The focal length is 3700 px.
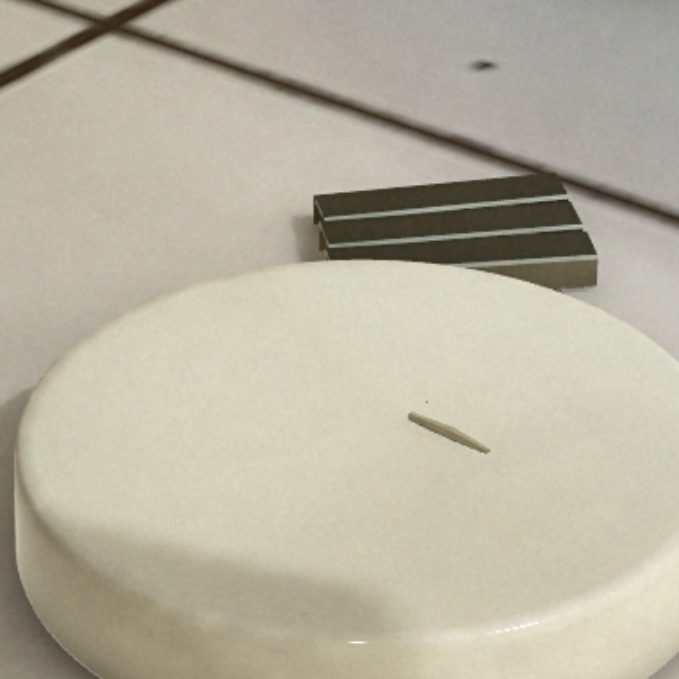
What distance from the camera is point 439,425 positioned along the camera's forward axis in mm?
484

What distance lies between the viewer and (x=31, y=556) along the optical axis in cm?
46.8

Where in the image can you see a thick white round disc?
[462, 416]

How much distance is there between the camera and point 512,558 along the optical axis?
0.456 meters

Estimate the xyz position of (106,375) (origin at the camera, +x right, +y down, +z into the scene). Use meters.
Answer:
(-0.031, 0.005, 0.491)

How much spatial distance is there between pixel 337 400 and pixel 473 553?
42 millimetres

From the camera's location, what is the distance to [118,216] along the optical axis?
1.859 ft

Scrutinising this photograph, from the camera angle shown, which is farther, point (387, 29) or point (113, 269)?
point (387, 29)

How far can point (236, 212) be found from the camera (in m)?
0.568

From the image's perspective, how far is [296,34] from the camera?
62.4 centimetres

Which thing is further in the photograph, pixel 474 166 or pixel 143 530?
pixel 474 166

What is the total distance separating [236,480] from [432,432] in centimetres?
2.9

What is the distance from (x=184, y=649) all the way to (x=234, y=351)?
0.206 ft

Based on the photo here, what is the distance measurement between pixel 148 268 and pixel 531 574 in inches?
4.70

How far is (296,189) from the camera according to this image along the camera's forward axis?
0.575 metres

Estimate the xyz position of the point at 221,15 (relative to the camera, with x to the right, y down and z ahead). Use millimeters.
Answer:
(-20, -55, 630)

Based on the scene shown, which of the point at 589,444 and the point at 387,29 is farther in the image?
the point at 387,29

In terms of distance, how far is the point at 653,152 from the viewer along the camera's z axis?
58.7 cm
